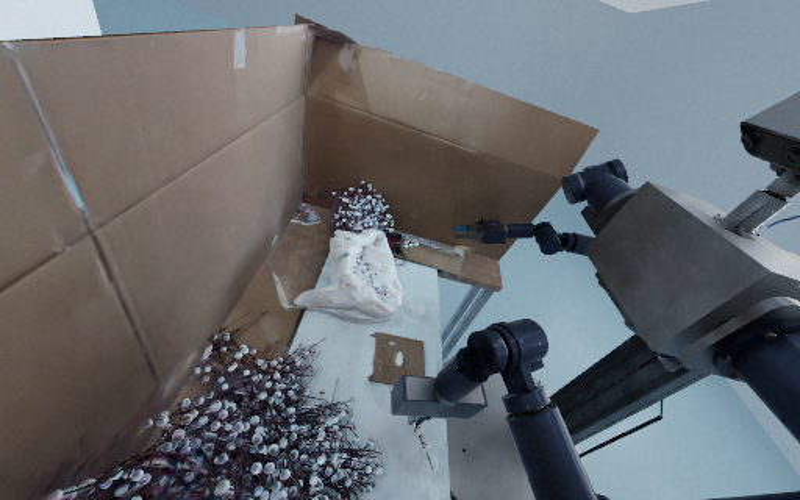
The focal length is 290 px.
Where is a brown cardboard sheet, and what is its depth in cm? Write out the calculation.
Position in the image: (389, 363)
Opposite edges: (373, 358), (424, 360)
Size in pixels = √((424 − 373)² + (360 − 358)²) = 51 px
Actual size ≈ 14.6 cm
Depth = focal length × actual size ÷ size in pixels = 290 × 14.6 ÷ 51 = 83.0 cm
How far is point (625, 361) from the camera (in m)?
0.857
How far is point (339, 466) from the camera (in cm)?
53.3
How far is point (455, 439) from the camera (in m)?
1.012
